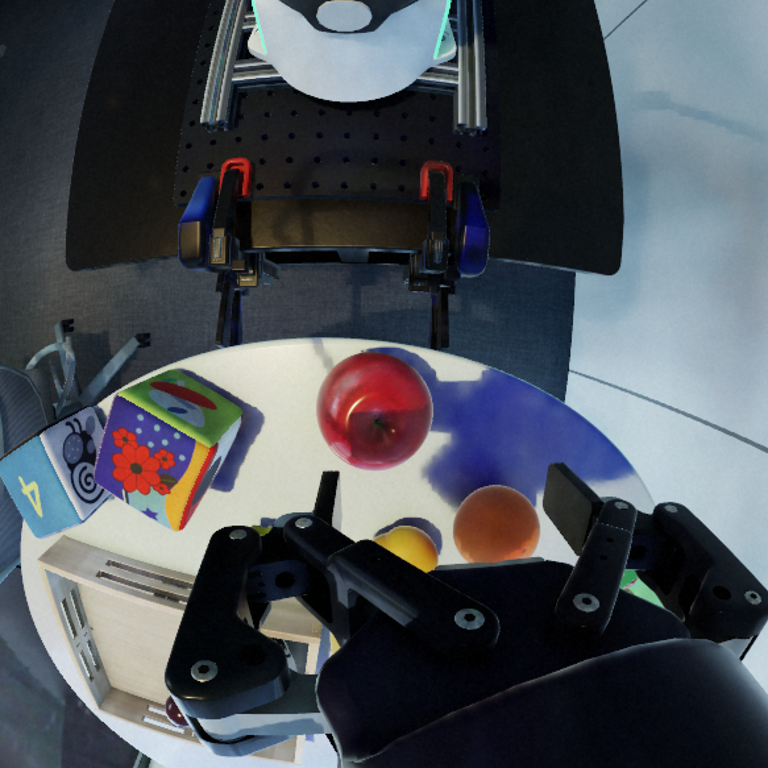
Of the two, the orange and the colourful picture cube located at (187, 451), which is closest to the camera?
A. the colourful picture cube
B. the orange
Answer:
A
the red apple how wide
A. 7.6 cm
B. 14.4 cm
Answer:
A
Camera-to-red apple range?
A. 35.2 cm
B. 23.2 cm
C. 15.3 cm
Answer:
B
